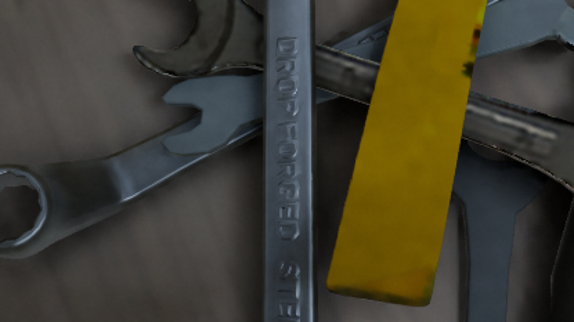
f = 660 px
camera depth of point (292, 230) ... 16.5 centimeters
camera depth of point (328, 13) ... 20.1 centimeters
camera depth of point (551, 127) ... 16.2 centimeters
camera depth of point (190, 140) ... 18.0 centimeters
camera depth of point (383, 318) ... 17.7 centimeters
